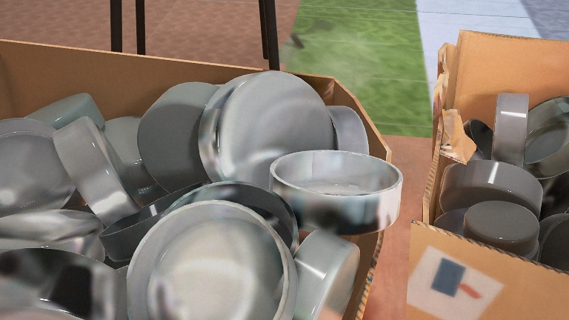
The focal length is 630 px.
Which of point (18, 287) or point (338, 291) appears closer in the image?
point (18, 287)

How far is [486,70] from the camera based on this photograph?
2.413 feet

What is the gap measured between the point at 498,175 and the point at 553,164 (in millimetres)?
98

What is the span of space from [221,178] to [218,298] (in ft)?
0.442

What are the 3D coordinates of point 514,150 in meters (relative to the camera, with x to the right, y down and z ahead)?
(0.241, -0.010, 0.664)

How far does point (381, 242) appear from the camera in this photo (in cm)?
48.0

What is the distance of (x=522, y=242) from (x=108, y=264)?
35.2 centimetres

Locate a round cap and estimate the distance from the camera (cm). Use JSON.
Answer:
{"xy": [327, 267], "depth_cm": 38.0}

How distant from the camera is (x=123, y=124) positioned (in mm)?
662

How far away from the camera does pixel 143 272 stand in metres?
0.385

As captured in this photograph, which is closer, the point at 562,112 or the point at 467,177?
the point at 467,177

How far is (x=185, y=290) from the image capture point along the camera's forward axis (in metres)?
0.388

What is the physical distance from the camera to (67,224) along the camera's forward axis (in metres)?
0.504

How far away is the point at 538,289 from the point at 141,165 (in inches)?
14.57

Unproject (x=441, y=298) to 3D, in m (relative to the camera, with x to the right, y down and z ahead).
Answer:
(0.107, 0.094, 0.433)

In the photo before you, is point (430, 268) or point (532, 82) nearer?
point (430, 268)

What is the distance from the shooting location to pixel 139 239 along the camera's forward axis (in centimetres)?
46.0

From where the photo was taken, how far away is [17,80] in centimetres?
69.2
